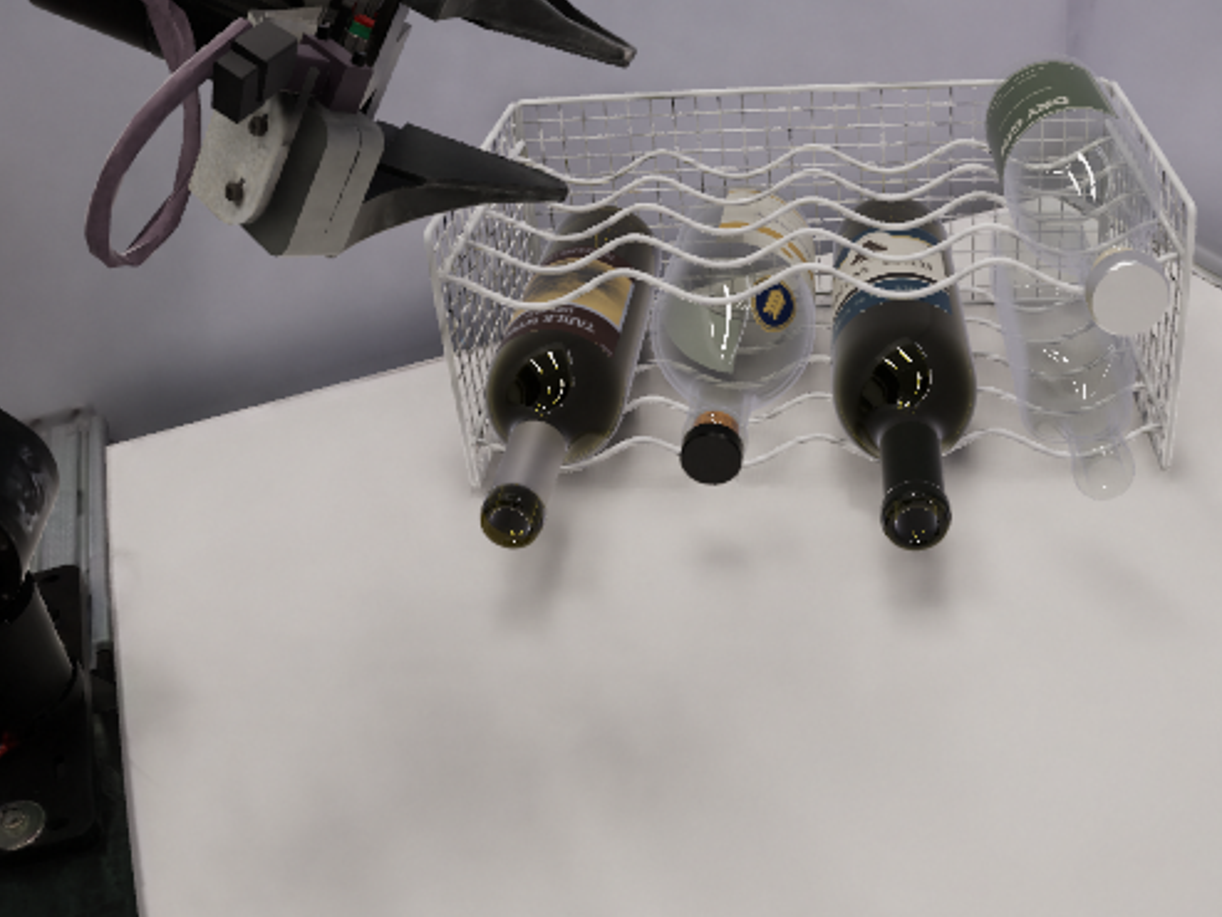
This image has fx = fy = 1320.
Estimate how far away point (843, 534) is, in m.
0.642
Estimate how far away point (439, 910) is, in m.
0.448
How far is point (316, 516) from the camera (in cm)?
68.4
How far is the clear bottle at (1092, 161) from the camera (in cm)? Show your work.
Real size ≈ 7.1 cm
Edge pixels: (1006, 198), (1140, 142)
Size in the image = √((1140 - 1006)² + (198 - 142)²) = 145 px
Distance from the camera = focal length · real size / size in the image = 1320 · 7.1 / 145 = 64.6 cm
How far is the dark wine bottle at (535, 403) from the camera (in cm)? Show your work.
Real size ≈ 7.1 cm
Edge pixels: (486, 390), (619, 426)
Size in the image = √((619 - 486)² + (426 - 390)²) = 138 px
Distance from the camera = focal length · real size / size in the image = 1320 · 7.1 / 138 = 67.9 cm
